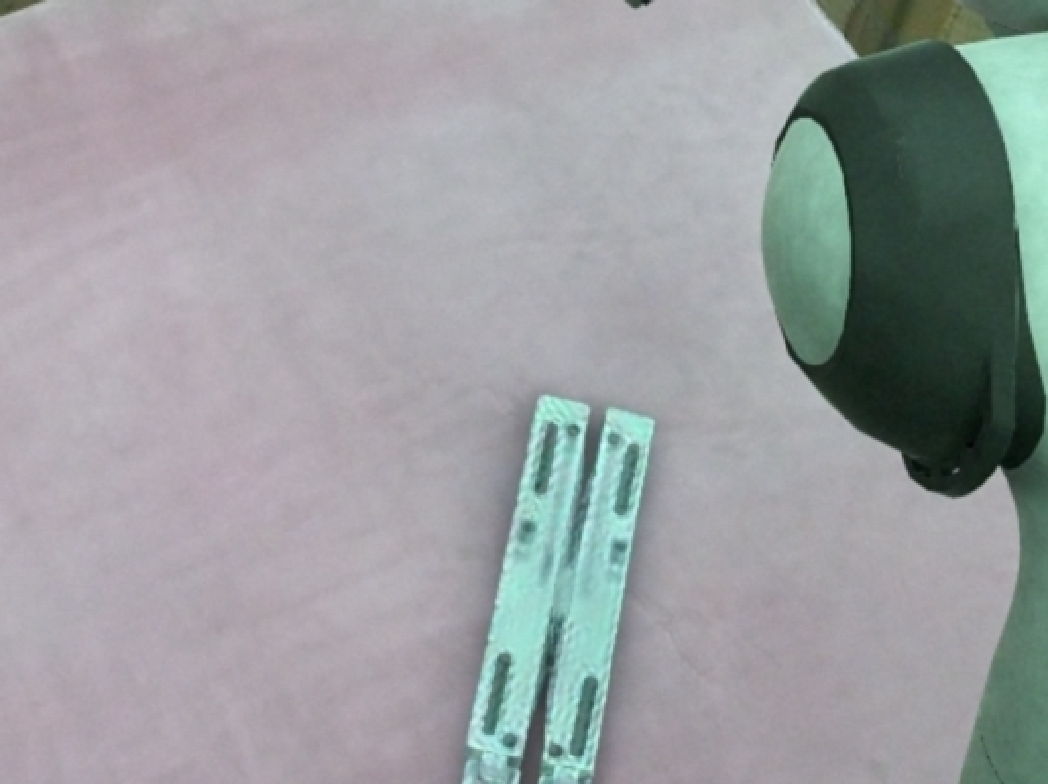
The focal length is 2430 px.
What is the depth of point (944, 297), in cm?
61.2
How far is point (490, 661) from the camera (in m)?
1.251
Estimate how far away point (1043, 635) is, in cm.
64.0
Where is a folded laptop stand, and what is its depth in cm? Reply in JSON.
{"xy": [557, 633], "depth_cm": 126.7}
